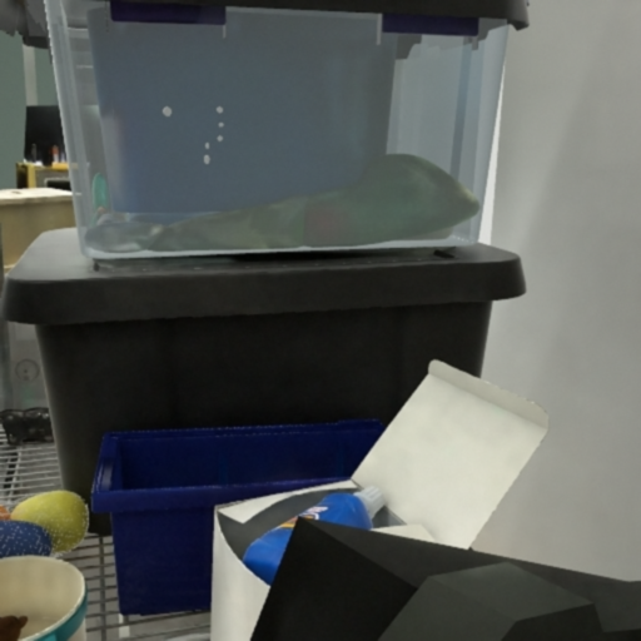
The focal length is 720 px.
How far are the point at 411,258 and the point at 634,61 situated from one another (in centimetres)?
75.3

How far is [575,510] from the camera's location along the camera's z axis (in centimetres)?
151.1

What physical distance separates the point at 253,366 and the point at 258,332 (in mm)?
38

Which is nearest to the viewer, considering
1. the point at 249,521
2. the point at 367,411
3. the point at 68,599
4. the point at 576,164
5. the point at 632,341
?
the point at 249,521

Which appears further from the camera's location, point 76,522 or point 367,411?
point 367,411

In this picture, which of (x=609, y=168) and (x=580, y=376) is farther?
(x=580, y=376)

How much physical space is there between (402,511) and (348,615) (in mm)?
325

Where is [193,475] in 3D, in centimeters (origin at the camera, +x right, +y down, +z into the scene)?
(-12.9, 15.7, 73.4)

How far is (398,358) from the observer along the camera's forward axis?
0.808 meters

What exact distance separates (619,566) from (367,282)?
3.237 feet

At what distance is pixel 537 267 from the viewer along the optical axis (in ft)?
5.209

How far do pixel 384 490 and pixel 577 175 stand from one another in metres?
1.060

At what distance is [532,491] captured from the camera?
1.652 metres

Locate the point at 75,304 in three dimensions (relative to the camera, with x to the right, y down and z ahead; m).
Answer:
(-0.228, -0.015, 0.672)

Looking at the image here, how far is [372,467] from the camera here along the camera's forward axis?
0.618 metres

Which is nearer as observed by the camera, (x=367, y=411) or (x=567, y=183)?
(x=367, y=411)

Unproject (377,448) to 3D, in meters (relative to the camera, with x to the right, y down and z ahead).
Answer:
(0.049, 0.111, 0.626)

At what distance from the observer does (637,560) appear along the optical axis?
1347 mm

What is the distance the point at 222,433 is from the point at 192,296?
0.480 ft

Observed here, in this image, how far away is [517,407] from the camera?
0.548 meters

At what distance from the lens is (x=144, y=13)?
0.659 m

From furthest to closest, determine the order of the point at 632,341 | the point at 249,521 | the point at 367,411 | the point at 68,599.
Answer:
the point at 632,341, the point at 367,411, the point at 68,599, the point at 249,521

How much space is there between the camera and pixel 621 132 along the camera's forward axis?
4.349 feet
